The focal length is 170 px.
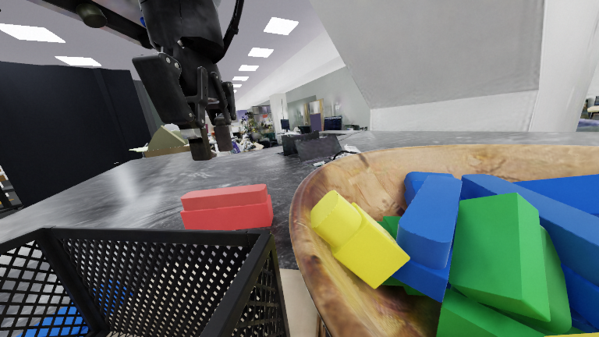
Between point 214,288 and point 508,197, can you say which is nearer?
point 214,288

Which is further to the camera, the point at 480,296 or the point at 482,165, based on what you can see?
the point at 482,165

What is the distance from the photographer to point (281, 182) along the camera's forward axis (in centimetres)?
44.0

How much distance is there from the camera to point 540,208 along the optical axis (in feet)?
0.388

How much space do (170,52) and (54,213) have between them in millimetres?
528

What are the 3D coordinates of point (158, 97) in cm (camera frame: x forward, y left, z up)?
(16.1, 13.1, 6.6)

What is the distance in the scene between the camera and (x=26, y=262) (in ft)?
0.218

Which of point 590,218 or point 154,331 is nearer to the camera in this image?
point 154,331

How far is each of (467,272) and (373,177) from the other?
0.536 feet

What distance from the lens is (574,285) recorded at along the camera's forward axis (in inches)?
3.68

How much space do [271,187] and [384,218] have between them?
0.279m

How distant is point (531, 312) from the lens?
0.082 m

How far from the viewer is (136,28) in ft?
0.698

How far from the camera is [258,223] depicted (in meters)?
0.258

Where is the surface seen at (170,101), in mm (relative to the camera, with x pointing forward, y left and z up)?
(162, 121, 62)

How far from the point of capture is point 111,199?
448 mm

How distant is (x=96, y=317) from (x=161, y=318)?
0.039 m
